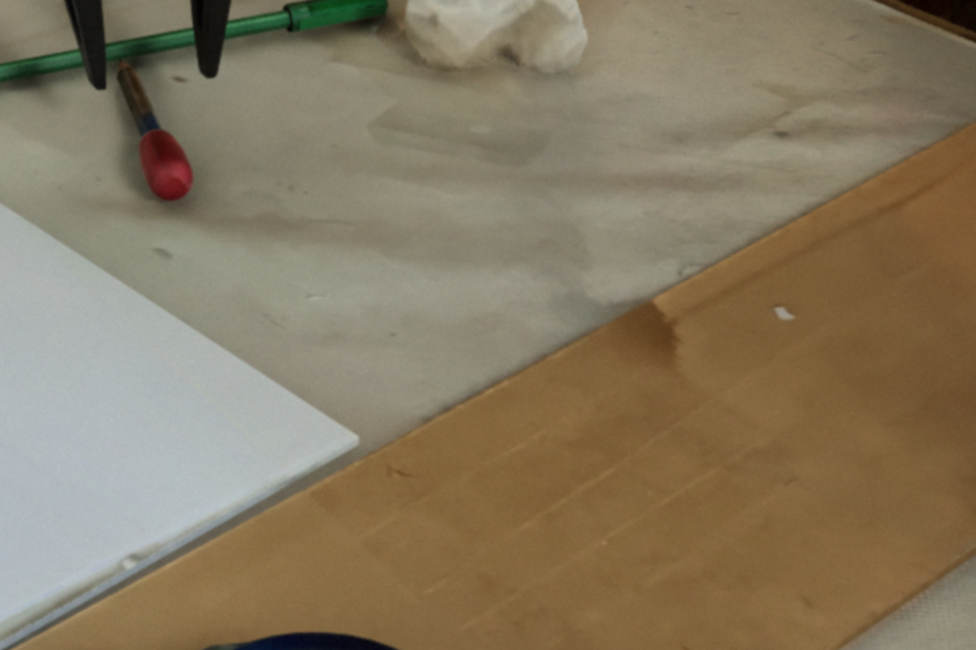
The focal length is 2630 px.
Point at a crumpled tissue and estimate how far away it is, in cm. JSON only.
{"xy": [519, 10], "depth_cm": 89.4}
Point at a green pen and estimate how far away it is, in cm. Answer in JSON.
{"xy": [71, 56], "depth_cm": 89.9}
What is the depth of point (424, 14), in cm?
89.5
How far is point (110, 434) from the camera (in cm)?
71.8
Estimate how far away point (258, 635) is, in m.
0.647
